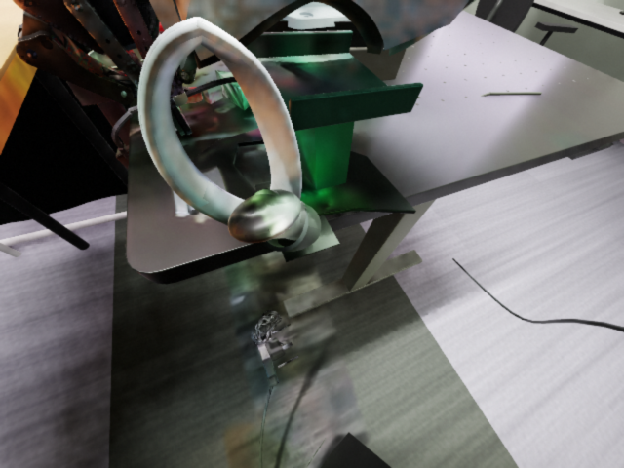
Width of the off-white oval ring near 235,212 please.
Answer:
approximately 2.3 in
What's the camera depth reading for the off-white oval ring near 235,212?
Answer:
approximately 5.1 in
